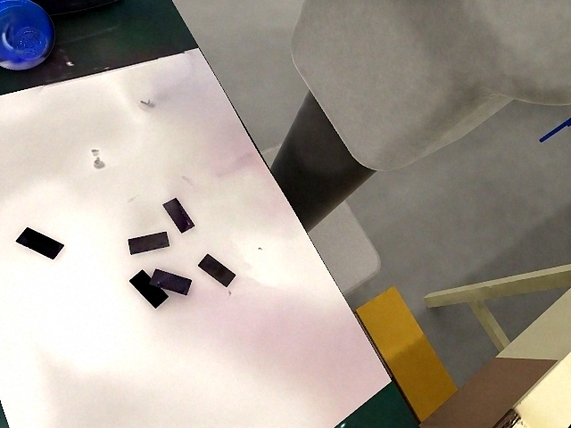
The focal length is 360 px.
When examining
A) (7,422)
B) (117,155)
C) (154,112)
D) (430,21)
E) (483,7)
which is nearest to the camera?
(483,7)

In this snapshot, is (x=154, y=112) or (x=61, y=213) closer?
(x=61, y=213)

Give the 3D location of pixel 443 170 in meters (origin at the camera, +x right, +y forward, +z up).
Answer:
(0.685, 1.539, 0.187)

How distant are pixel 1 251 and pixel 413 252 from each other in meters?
1.274

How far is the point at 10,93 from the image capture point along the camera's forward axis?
15.99 inches

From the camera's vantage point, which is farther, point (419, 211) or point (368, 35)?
point (419, 211)

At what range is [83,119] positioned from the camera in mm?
417

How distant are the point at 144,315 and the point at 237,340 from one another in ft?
0.326

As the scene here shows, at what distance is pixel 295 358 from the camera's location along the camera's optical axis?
39.0 cm

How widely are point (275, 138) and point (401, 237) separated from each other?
2.030 feet

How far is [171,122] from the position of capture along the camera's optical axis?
1.463 ft

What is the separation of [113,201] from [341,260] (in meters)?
0.687

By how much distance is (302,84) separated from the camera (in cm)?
149.3

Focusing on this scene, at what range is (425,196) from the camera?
1.465 meters

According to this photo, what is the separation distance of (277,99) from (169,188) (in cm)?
110.9

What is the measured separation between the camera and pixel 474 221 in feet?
4.886

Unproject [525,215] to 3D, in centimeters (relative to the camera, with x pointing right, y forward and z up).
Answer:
(106.7, 157.8, -0.6)

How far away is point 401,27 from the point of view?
0.757 ft

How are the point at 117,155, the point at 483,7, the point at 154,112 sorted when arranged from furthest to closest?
the point at 154,112 > the point at 117,155 > the point at 483,7

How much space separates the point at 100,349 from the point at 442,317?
1.242 meters

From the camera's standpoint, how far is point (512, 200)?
5.209ft

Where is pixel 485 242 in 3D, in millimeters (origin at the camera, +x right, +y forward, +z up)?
(826, 1467, -120)
